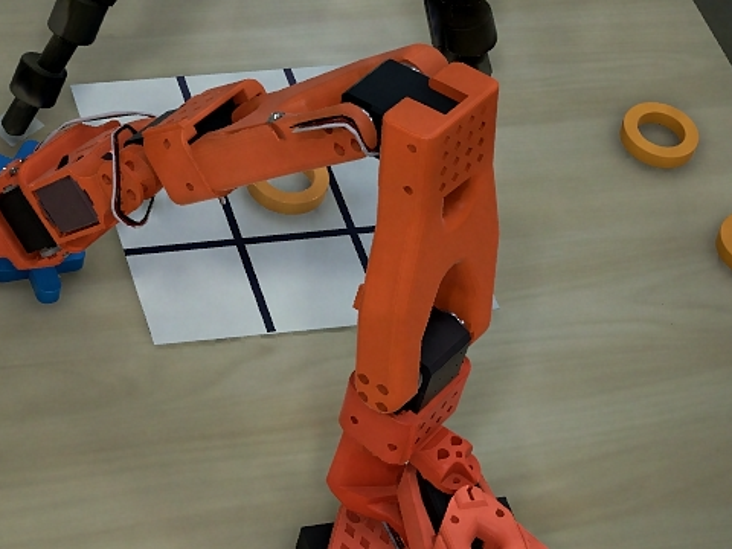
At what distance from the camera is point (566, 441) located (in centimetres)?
116.7

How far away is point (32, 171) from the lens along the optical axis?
107.6 centimetres

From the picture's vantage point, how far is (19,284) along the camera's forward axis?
1166 millimetres

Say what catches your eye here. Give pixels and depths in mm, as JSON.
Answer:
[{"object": "orange circle", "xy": [641, 113], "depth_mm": 1323}]

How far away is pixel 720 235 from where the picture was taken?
1271 millimetres

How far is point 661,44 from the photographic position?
1.381 metres

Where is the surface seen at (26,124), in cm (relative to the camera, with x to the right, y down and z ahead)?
(-17.2, -7.6, 122.2)

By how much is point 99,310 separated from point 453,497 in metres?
0.233

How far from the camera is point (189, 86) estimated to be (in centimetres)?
127.9

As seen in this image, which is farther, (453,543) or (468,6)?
(468,6)

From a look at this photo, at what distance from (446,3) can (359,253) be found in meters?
0.148

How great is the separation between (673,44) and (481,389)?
301 mm

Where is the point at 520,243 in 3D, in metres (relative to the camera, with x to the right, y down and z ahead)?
(0.080, -0.016, 1.252)

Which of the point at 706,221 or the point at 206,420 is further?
the point at 706,221

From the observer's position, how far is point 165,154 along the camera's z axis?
1006mm

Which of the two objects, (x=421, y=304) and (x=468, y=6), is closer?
(x=421, y=304)

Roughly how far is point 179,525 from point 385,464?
0.104m

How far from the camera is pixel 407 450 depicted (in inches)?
39.84
